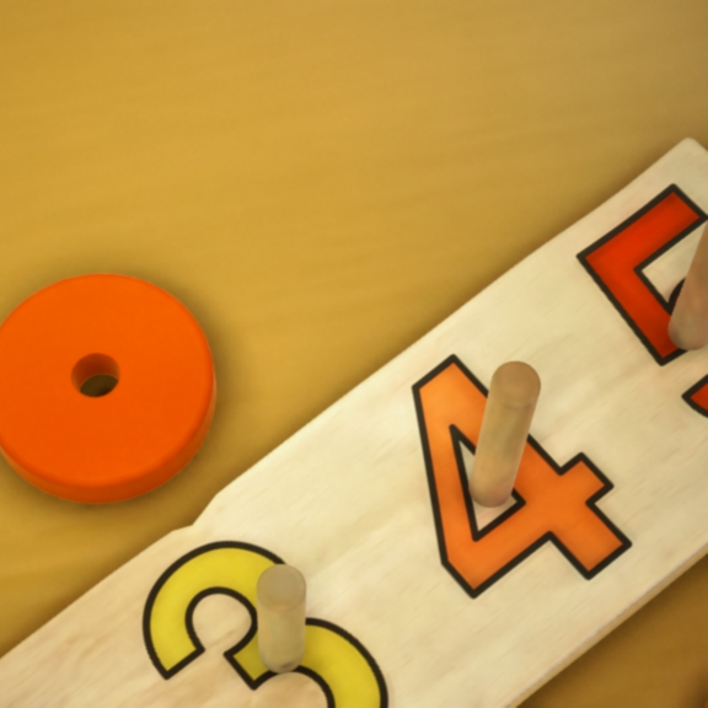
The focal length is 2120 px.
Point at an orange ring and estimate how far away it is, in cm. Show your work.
Pixel: (49, 413)
Edge pixels: (71, 277), (126, 499)
Size in the image = sqrt((126 - 71)^2 + (499 - 277)^2) = 229 px
Actual size ≈ 3.8 cm
Depth = focal length * actual size / size in the image = 2120 * 3.8 / 229 = 35.2 cm
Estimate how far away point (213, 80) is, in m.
0.37
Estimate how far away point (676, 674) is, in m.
0.32
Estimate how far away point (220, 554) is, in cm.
32.1
